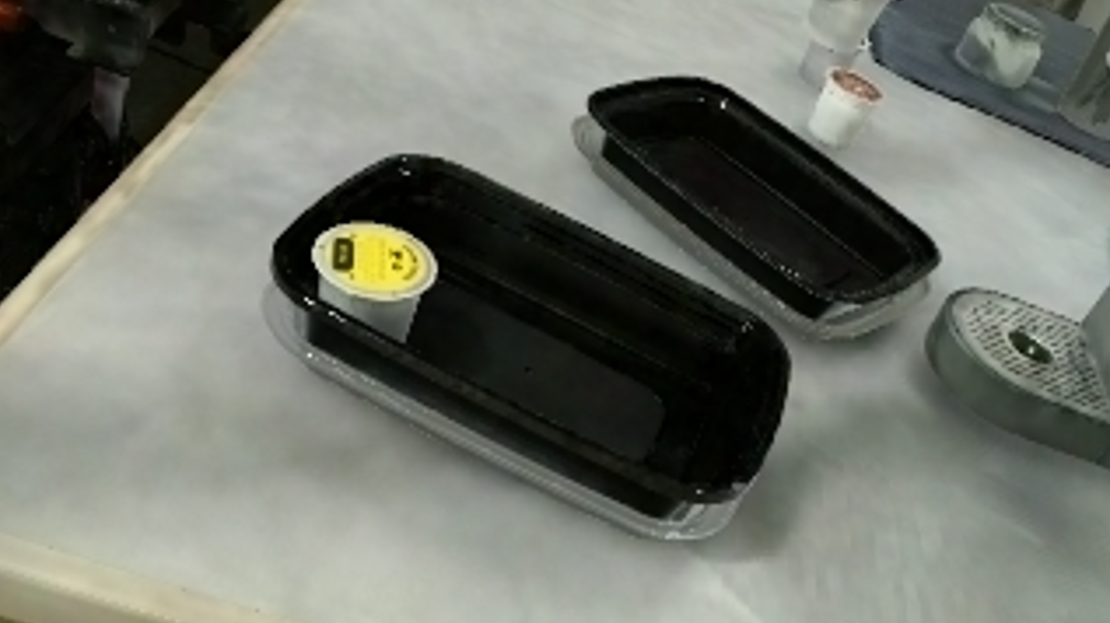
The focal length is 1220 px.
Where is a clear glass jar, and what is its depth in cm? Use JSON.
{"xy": [992, 47], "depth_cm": 114.3}
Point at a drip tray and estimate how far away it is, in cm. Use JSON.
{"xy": [1006, 376], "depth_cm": 67.0}
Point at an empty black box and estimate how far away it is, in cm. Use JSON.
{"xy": [730, 204], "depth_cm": 75.7}
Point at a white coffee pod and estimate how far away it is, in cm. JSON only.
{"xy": [835, 19], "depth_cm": 73.0}
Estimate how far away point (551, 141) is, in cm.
75.5
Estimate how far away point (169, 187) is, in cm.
57.9
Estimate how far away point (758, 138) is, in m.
0.80
